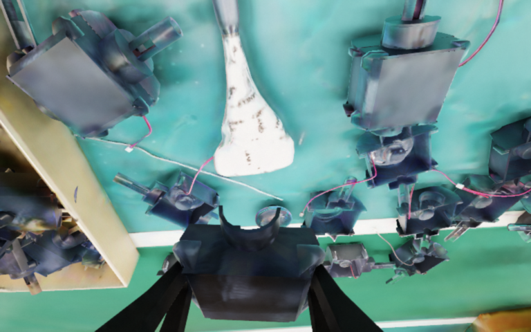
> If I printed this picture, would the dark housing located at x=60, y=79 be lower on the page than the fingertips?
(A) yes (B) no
(B) no
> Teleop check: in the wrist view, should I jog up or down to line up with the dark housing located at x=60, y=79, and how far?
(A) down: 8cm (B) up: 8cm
(B) up: 8cm
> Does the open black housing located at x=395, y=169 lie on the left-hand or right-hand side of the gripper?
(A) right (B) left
(A) right
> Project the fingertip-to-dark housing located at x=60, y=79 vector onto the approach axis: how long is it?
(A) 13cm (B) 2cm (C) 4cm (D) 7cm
(D) 7cm
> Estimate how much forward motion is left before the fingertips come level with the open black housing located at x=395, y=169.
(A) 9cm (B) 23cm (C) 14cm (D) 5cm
(C) 14cm
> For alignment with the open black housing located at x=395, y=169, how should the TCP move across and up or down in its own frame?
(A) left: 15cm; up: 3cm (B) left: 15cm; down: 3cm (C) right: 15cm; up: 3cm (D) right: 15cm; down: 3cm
(D) right: 15cm; down: 3cm
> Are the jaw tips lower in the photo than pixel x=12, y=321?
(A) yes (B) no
(B) no
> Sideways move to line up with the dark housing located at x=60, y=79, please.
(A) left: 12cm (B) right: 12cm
(A) left: 12cm
